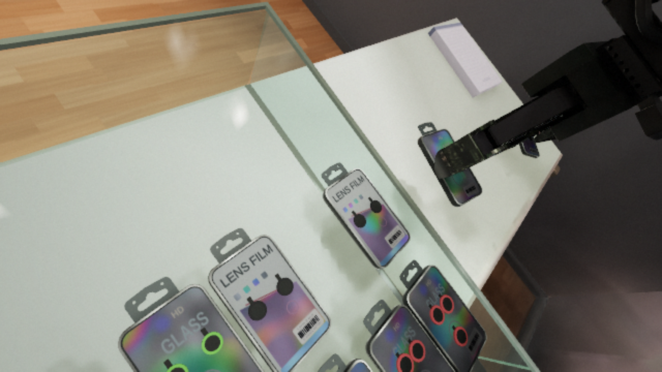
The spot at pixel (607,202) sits 1.30 metres from the camera.
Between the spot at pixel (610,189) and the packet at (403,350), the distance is 1.52 metres.
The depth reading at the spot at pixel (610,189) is 1.27 metres.
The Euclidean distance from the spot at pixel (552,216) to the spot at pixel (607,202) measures 0.23 metres.
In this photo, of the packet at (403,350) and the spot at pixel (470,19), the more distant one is the spot at pixel (470,19).
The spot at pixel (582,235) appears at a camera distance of 1.44 metres.
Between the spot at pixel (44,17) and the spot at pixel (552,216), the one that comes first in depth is the spot at pixel (44,17).
